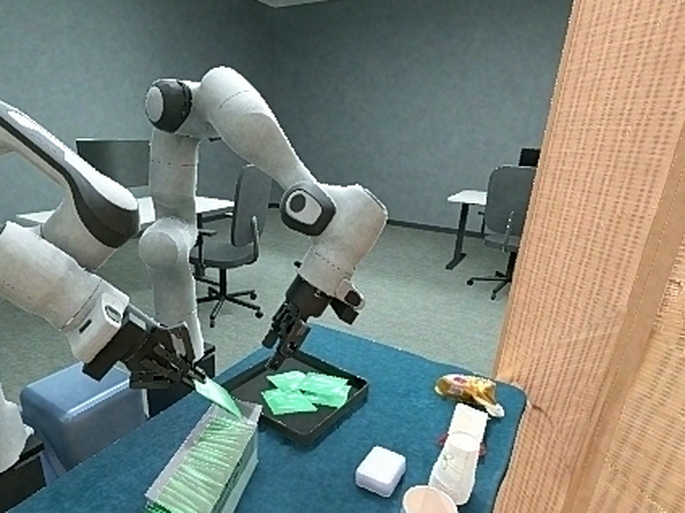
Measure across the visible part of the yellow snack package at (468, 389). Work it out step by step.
Real size ≈ 13.7 cm
Opposite edges: (436, 383), (494, 394)
Apparent size = √((494 - 436)² + (394 - 383)²) = 59 px
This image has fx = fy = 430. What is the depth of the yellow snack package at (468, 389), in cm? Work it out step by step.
Depth = focal length × real size / apparent size = 430 × 13.7 / 59 = 99.8 cm
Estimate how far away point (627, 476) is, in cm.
98.4
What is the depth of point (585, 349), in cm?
103.0
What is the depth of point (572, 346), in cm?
106.4
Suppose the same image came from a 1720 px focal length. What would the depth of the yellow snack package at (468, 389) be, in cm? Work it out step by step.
Depth = focal length × real size / apparent size = 1720 × 13.7 / 59 = 399.4 cm
